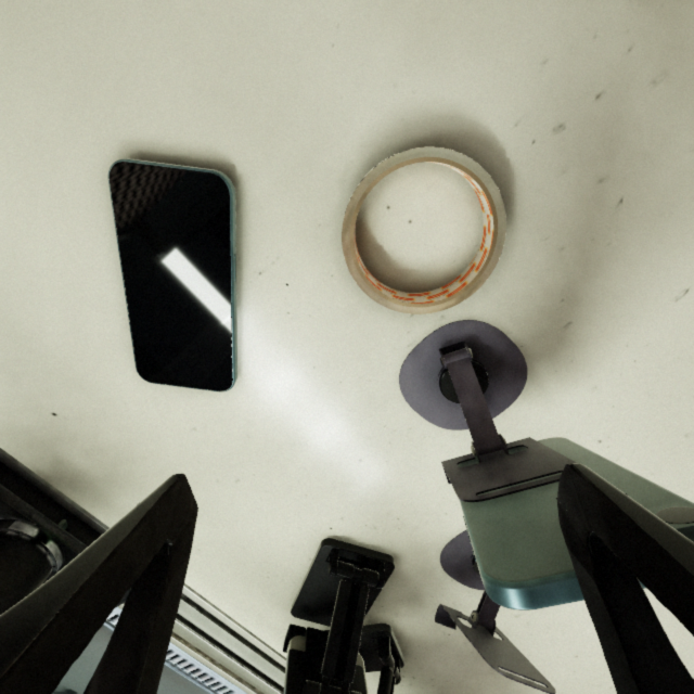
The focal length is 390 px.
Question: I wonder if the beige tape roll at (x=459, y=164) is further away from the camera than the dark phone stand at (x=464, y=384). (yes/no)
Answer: no

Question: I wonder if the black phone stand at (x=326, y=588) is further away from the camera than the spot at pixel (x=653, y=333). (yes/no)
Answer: yes

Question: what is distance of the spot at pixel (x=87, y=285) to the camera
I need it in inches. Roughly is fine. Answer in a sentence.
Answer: The distance from the camera to the spot at pixel (x=87, y=285) is 10 inches.

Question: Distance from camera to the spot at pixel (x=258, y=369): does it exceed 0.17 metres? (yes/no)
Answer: yes

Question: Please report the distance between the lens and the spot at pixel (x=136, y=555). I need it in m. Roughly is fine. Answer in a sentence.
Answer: In this image, the depth of the spot at pixel (x=136, y=555) is roughly 0.08 metres.

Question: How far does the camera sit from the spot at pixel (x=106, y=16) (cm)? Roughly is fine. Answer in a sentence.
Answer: The z-distance from the camera to the spot at pixel (x=106, y=16) is 20 centimetres.

